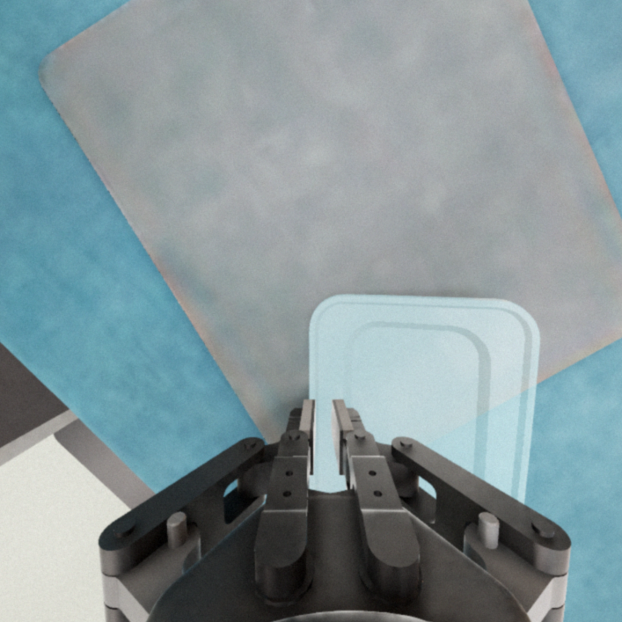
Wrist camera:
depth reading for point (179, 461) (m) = 0.19
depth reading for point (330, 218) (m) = 0.16
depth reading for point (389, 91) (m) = 0.15
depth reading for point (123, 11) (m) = 0.15
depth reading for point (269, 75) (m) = 0.15
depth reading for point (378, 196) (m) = 0.16
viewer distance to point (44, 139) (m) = 0.16
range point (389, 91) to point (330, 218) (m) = 0.07
